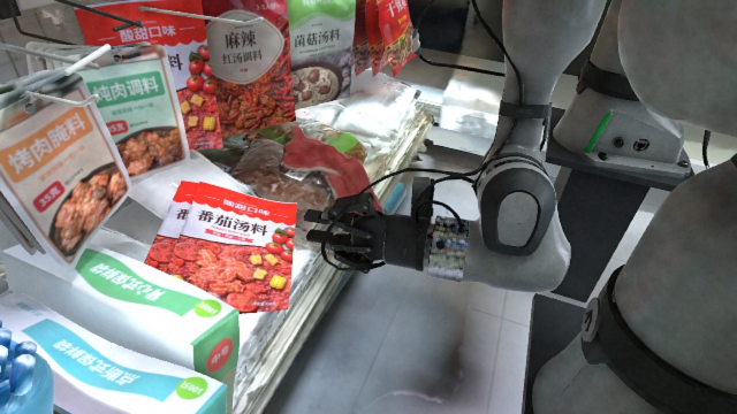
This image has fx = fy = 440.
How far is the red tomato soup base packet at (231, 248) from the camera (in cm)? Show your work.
True size: about 14.9 cm
Endpoints: (179, 236), (292, 262)
Apparent size = sqrt((292 - 179)^2 + (262 - 236)^2) = 116 px
Distance = focal length * true size / apparent size = 440 * 14.9 / 116 = 56.5 cm
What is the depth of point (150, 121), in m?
0.505
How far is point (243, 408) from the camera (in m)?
0.539
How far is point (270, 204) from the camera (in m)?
0.700
